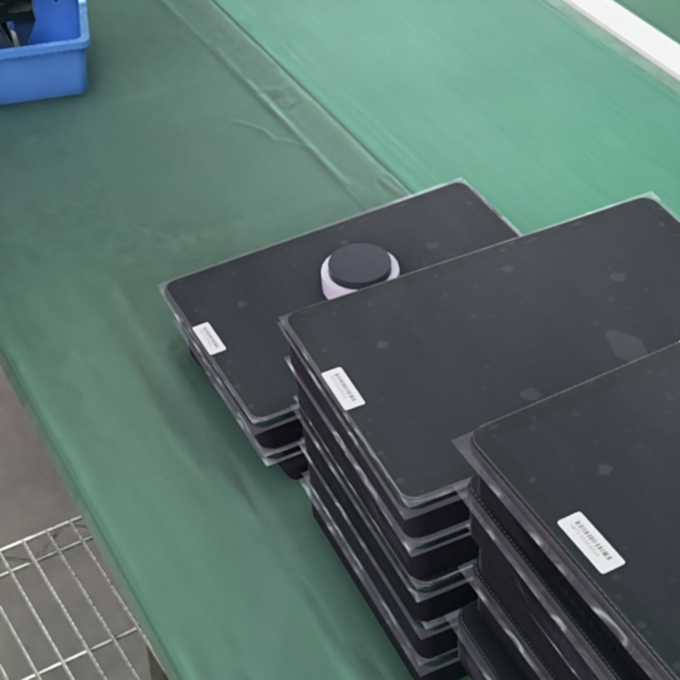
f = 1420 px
**At what distance from the camera does the wire shelf at (156, 670) appear? Round it.**
123cm

**Camera-to-point (334, 88) range? Round it.**
126cm

**Determine the distance from the wire shelf at (156, 670) to point (632, 297). Round it.**
64cm

**In the actual world, point (351, 166) is how far from the black rectangular slab at (440, 586)? Round it.**
52cm

**Tell me if point (517, 595) is beyond 100cm from the camera. Write 1 for yes and 0 for no.**
0

**Looking at this photo, would you say the black rectangular slab at (440, 586) is nearer to the camera than point (351, 166)? Write 1 for yes and 0 for no.**
1

**What is the depth value of point (463, 266)? Round it.**
80cm

